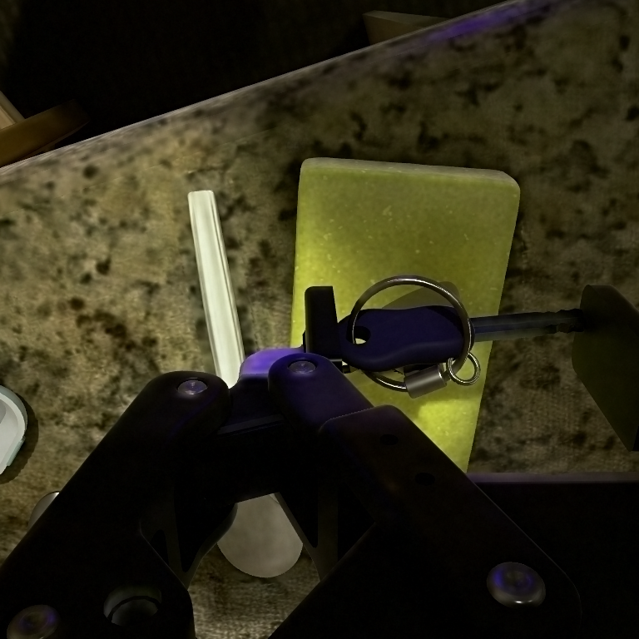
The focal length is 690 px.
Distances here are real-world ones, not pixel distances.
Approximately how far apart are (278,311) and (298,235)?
4.2cm

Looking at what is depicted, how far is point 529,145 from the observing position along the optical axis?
223 mm

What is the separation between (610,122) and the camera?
0.220m

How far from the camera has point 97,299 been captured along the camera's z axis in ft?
0.802

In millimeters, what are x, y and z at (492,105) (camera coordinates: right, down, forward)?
(55, -68, 218)

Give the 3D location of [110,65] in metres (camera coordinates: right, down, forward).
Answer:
(-0.341, -0.415, 1.122)

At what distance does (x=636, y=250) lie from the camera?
0.239 metres

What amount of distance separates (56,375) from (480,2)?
104.3cm

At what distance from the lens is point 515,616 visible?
0.065 m

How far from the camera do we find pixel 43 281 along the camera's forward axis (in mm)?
241

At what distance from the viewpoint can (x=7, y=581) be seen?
0.245 feet

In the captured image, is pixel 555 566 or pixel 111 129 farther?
pixel 111 129

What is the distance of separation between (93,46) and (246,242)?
1025mm

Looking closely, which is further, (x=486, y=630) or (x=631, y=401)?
(x=631, y=401)

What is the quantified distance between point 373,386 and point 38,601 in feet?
0.559

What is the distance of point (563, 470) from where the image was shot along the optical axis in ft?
0.913

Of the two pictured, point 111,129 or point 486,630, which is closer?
point 486,630

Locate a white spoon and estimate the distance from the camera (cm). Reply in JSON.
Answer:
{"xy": [221, 301], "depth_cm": 24.1}
